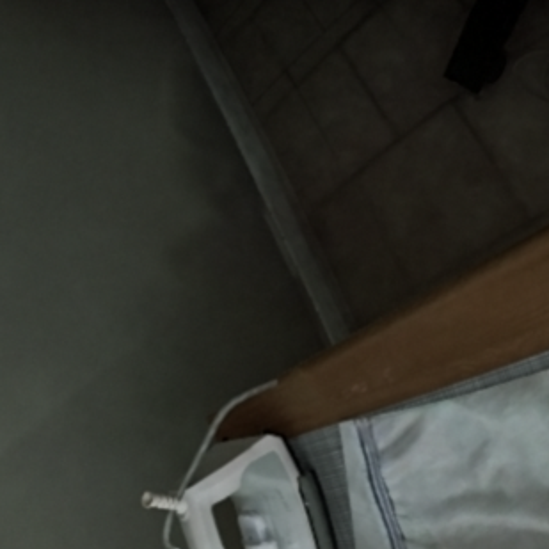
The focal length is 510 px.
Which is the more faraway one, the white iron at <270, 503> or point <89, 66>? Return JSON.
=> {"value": "point <89, 66>"}
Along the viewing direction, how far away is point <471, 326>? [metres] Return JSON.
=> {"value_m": 0.354}
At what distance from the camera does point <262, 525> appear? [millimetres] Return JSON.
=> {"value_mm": 450}
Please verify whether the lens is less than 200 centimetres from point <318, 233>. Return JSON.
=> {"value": true}
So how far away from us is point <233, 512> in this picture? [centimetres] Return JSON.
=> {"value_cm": 77.4}
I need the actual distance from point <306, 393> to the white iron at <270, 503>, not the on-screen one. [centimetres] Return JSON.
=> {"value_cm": 11.4}
